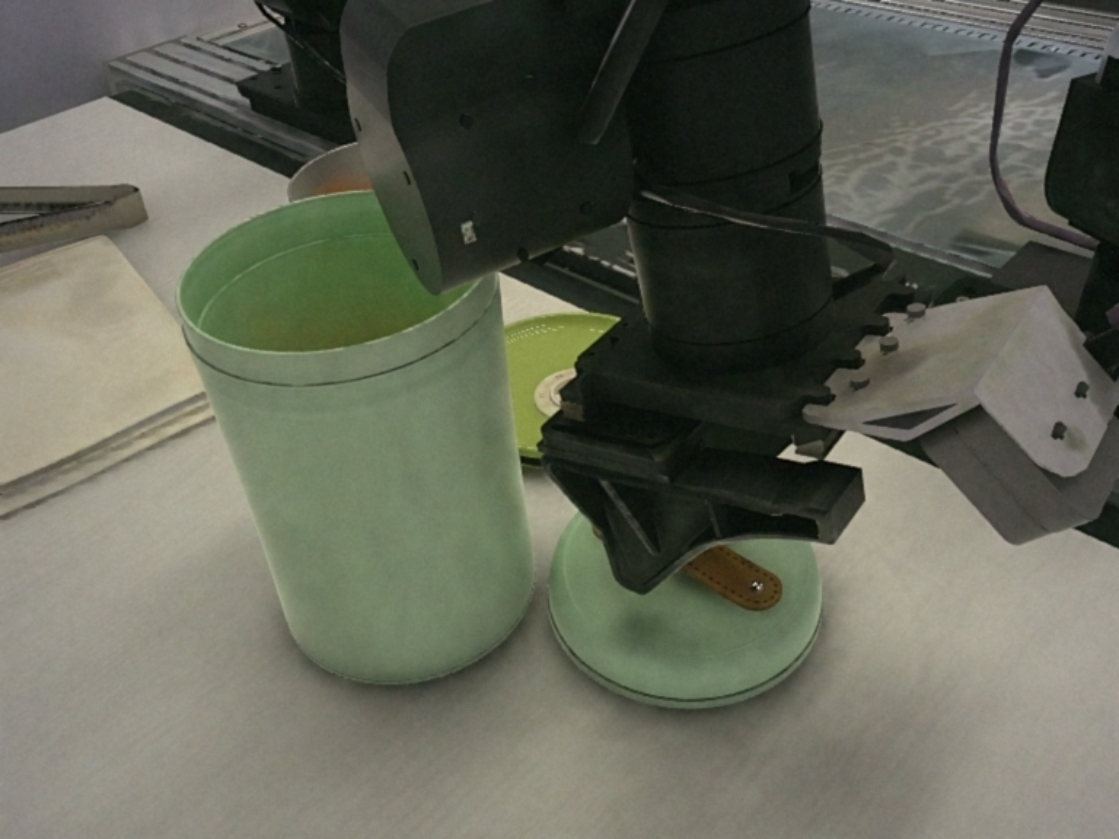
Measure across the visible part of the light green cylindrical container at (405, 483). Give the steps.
Real span: about 18.6 cm
Edge pixels: (303, 199), (470, 663)
Span in pixels = sqrt((470 - 303)^2 + (663 - 199)^2) = 493 px
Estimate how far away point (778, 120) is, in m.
0.256
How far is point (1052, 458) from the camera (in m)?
0.242
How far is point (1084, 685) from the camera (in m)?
0.369
